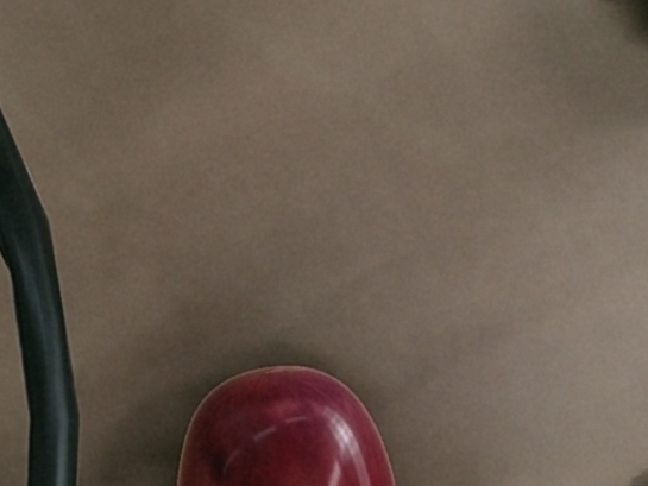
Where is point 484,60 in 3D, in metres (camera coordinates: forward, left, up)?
(0.223, -0.054, 0.061)

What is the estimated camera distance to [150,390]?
20.9 cm

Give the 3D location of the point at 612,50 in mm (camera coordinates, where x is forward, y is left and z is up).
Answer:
(224, -97, 64)

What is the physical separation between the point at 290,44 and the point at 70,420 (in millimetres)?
172

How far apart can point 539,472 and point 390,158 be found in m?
0.117

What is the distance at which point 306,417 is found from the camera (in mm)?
159

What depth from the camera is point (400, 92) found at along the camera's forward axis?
222 millimetres

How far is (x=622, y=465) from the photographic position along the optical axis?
208 millimetres

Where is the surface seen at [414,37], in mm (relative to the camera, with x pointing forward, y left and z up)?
(224, -30, 69)

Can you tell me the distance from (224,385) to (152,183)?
7.9cm

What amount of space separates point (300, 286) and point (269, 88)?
2.70 inches

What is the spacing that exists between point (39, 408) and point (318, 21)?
0.588ft

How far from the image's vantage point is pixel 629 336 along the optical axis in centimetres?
21.3

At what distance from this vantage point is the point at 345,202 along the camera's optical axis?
21.7cm

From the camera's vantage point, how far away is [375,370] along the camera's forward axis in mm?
211

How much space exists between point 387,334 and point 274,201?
59 mm

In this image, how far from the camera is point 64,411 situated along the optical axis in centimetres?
7.7

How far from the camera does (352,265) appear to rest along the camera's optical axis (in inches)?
8.46
